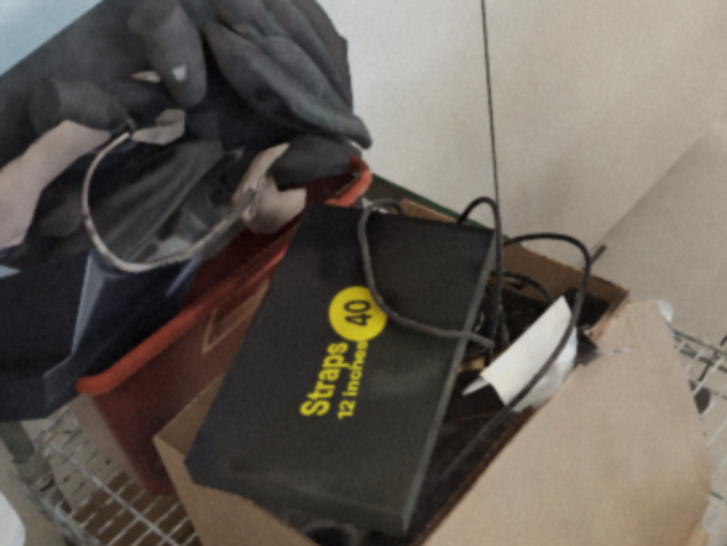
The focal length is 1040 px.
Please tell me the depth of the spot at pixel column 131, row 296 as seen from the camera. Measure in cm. Roughly 84.6 centimeters
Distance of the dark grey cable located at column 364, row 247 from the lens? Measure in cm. Roughly 79.5 centimeters
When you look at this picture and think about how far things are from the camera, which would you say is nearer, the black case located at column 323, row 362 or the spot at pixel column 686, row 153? The black case located at column 323, row 362
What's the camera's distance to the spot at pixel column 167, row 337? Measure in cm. Roughly 86.8 centimeters
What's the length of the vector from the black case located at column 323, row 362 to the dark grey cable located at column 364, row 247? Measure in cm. Roughly 10.4 centimeters
